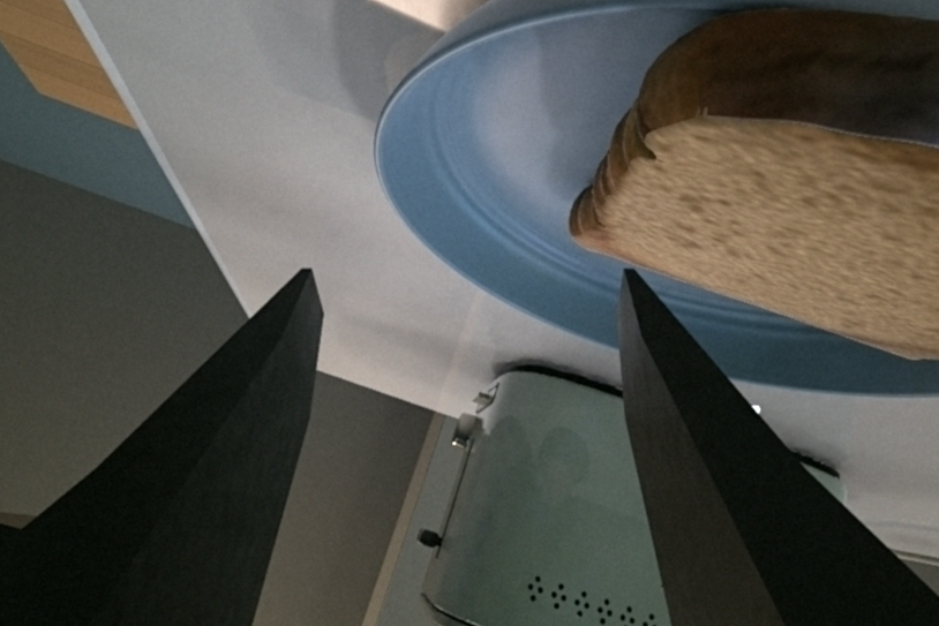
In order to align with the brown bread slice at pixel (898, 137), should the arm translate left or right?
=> Should be right.
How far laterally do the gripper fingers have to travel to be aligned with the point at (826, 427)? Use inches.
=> Should be 8.1 inches to the right.
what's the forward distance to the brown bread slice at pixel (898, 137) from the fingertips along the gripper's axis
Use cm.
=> 0.7 centimetres in the pointing direction.
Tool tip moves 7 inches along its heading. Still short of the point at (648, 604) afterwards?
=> no
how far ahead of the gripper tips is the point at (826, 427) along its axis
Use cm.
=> Approximately 16.6 centimetres.
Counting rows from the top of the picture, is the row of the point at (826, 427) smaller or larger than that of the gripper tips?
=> The row number is larger for the point at (826, 427).
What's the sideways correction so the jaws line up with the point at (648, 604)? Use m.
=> 0.095 metres to the right.
